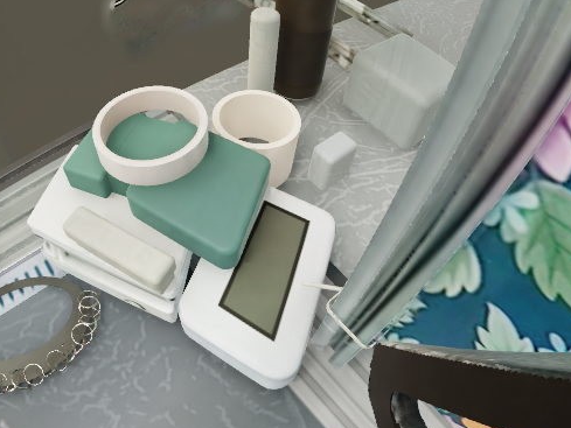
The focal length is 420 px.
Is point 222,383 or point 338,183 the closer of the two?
point 222,383

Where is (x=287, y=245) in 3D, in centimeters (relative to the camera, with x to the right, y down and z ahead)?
(0.2, 2.4, 32.2)

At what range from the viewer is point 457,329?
23.6 cm

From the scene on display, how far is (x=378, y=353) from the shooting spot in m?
0.088

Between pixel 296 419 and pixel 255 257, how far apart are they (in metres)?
0.126

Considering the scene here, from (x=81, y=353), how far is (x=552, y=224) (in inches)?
12.55

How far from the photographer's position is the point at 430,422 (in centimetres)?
29.8

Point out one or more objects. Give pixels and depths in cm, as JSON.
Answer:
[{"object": "green block", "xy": [217, 224], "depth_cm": 28.7}, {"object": "key holder", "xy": [6, 373], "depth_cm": 26.6}, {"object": "beige elongated block", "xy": [127, 257], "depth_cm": 26.4}]

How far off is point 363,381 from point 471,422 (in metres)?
0.092

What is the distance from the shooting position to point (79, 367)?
0.931 feet

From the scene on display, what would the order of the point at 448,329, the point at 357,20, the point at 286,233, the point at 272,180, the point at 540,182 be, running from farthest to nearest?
1. the point at 357,20
2. the point at 272,180
3. the point at 286,233
4. the point at 448,329
5. the point at 540,182

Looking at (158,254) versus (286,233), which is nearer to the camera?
(158,254)

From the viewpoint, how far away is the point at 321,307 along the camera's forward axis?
1.114ft

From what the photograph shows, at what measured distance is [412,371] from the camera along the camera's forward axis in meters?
0.071

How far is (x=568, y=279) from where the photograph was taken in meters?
0.158

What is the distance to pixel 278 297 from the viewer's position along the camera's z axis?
0.297 meters

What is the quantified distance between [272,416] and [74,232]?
19.5 centimetres

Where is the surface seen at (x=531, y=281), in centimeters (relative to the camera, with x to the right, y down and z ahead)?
(11.6, 3.2, 17.5)
